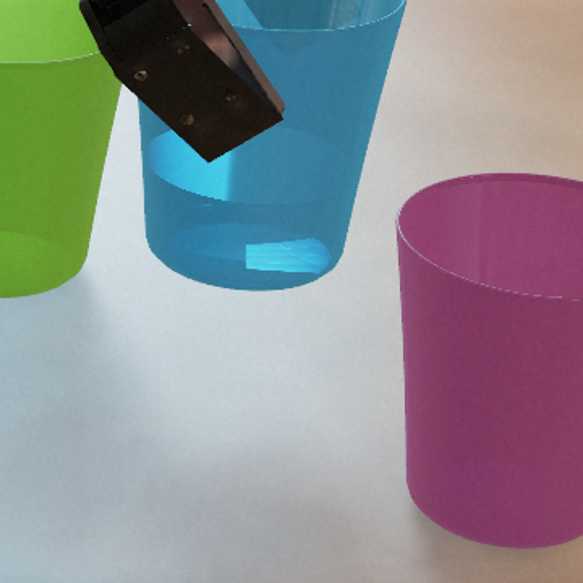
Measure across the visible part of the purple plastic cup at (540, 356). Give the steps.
Physical size ≈ 10.6 cm
Endpoints: (540, 174), (540, 546)
Size in the image = 546 - 174 = 372 px
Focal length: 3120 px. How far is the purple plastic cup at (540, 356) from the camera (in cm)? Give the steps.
Distance from the camera = focal length * physical size / size in the image = 3120 * 10.6 / 372 = 88.9 cm
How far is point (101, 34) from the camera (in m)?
0.827
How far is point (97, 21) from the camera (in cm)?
82.7
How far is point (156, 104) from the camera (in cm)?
83.5
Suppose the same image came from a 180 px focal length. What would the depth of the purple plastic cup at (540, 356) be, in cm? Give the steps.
Distance from the camera = focal length * physical size / size in the image = 180 * 10.6 / 372 = 5.1 cm
